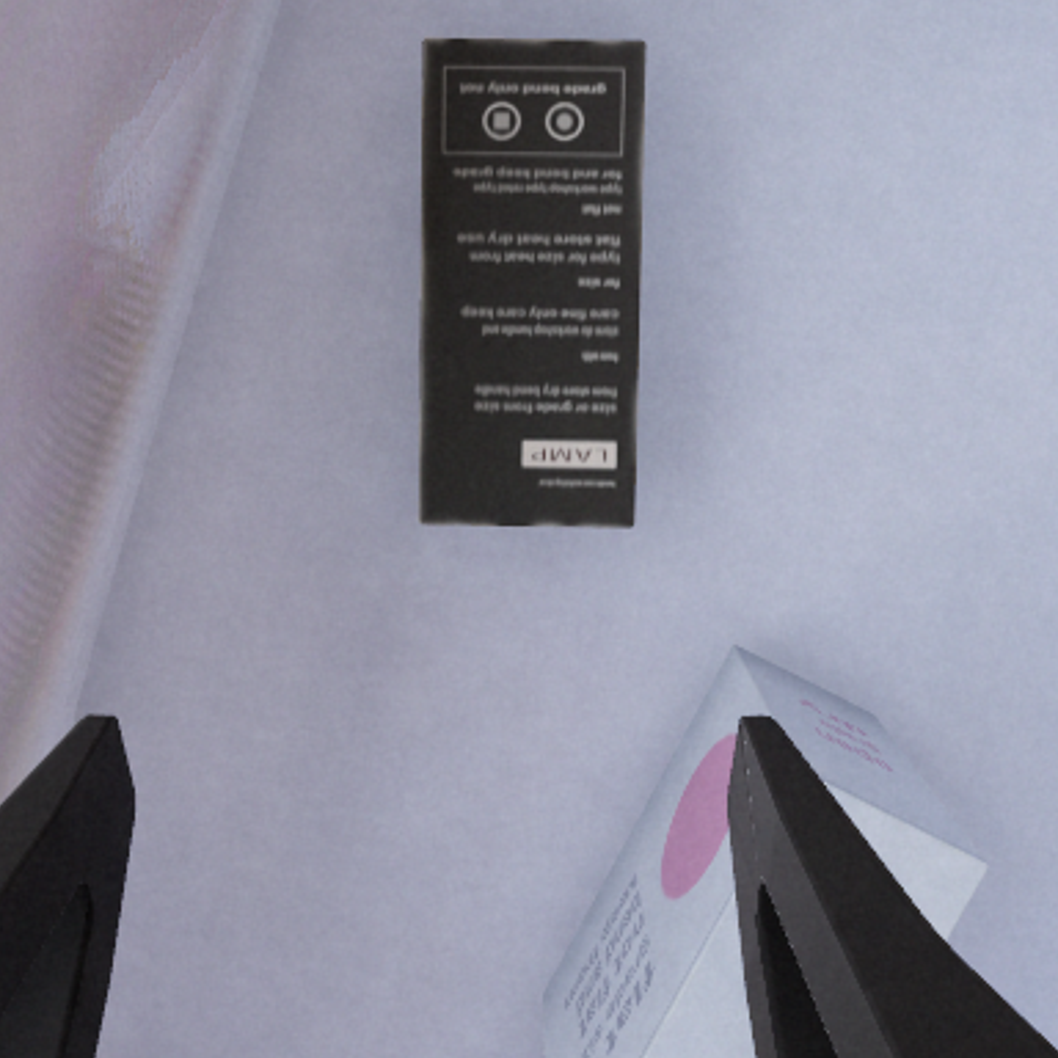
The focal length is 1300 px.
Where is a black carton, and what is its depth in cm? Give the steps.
Pixel: (530, 254)
Edge pixels: (529, 525), (534, 38)
Span in the image = sqrt((534 - 529)^2 + (525 - 38)^2) = 487 px
Real span: about 8.2 cm
Distance from the camera = focal length * real span / span in the image = 1300 * 8.2 / 487 = 21.9 cm
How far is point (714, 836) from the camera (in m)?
0.222
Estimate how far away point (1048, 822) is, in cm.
26.5
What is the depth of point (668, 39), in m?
0.253
